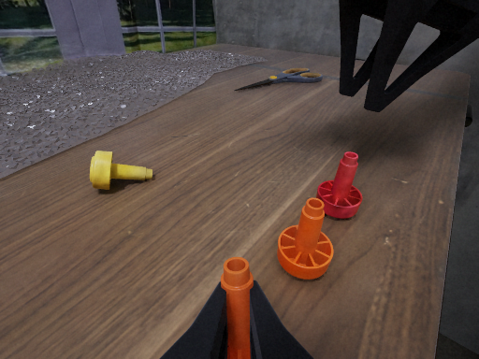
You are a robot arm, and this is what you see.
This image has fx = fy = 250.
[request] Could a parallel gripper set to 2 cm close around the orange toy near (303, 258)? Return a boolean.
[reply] False
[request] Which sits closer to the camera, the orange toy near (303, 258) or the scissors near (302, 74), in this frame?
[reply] The orange toy
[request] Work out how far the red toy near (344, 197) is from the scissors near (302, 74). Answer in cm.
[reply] 39.7 cm
